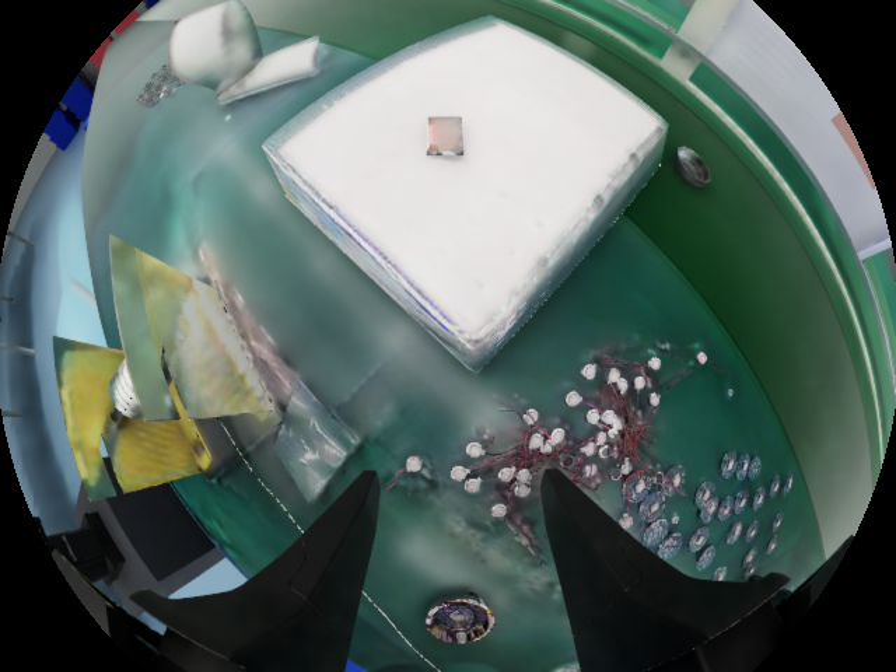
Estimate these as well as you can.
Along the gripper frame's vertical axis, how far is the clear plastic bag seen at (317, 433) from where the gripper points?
Shift 2 centimeters down.
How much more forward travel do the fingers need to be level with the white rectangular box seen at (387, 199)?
Around 8 centimeters to go.
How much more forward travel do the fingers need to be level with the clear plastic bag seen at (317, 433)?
Around 5 centimeters to go.
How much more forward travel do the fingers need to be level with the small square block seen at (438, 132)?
Around 9 centimeters to go.
